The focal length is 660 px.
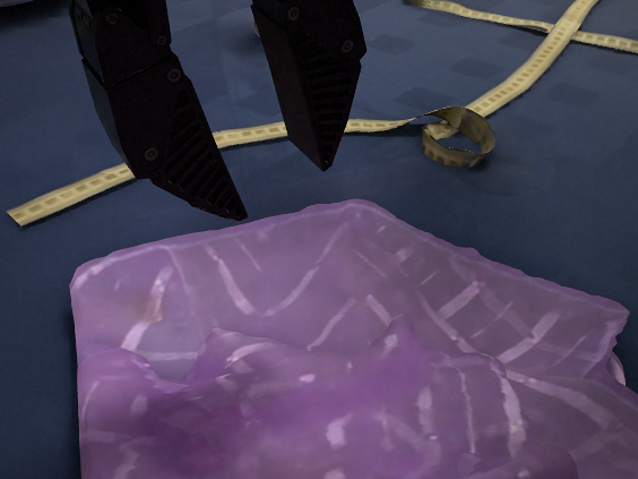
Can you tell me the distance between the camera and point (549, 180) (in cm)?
45.4

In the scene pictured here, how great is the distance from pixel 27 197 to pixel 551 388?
1.053 feet

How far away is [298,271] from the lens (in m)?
0.355

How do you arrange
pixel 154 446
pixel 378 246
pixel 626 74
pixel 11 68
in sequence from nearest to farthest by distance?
pixel 154 446 → pixel 378 246 → pixel 11 68 → pixel 626 74

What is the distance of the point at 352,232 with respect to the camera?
37.2cm

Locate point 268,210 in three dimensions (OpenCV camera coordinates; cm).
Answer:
(-3.1, -1.8, 41.6)

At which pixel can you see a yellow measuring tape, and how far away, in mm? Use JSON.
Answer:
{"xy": [454, 121], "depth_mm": 490}

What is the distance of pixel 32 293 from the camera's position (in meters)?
0.357

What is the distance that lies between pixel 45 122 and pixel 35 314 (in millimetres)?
182

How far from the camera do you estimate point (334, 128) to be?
25.8 centimetres

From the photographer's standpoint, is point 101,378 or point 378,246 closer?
point 101,378

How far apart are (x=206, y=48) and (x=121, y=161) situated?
16.9 cm

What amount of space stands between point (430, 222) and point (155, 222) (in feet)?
0.554

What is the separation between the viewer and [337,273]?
35.6 cm

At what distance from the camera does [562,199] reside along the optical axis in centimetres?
43.9

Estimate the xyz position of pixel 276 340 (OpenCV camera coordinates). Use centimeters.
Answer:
(-2.1, 5.0, 33.1)

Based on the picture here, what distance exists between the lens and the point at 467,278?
1.167 ft

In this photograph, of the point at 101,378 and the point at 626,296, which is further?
the point at 626,296
